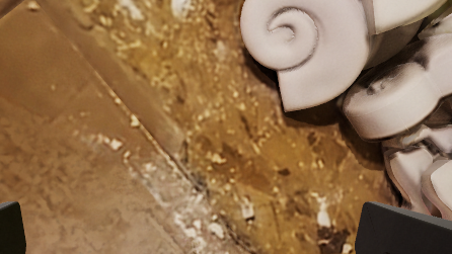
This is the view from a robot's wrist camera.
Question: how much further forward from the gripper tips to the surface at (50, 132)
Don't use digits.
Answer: Twelve centimetres.

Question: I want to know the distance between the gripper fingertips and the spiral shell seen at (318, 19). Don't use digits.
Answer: Seventeen centimetres.

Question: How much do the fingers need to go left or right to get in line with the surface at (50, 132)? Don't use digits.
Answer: Left: seven centimetres.

